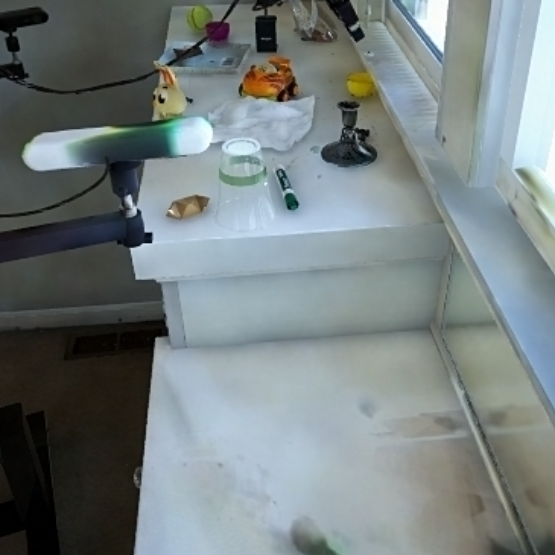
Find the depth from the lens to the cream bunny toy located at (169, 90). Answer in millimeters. Estimated at 1140mm.
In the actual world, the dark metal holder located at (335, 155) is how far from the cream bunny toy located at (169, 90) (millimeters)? Around 299mm.
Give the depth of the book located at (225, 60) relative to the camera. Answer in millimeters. 1472mm from the camera.
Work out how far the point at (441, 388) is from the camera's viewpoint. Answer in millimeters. About 1007mm from the camera.
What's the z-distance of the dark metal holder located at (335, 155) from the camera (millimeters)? That's 1114mm.
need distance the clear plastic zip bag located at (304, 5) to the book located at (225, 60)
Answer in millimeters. Around 313mm, point to point.
